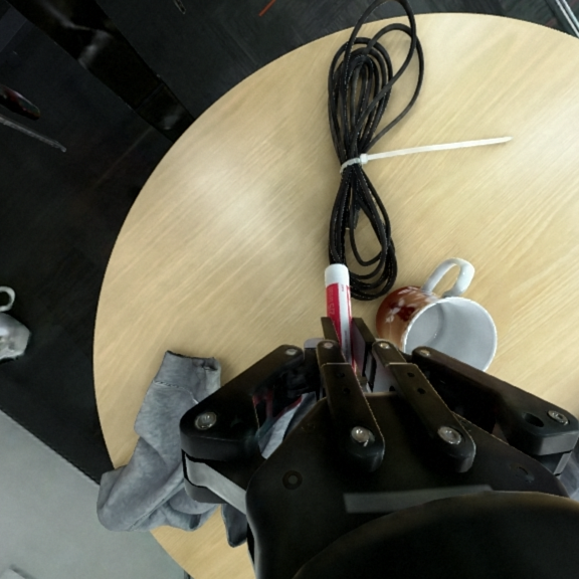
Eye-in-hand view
1. pointing at the black coiled cable at column 354, row 158: required horizontal and vertical move
Use a full sentence.
You point straight at the black coiled cable at column 354, row 158 after moving 35 millimetres right and 134 millimetres up.
2. How far past the fingertips, in the pointing direction, is the black coiled cable at column 354, row 158? Use a full sentence.
The approach-axis offset between the TCP and the black coiled cable at column 354, row 158 is 137 millimetres.
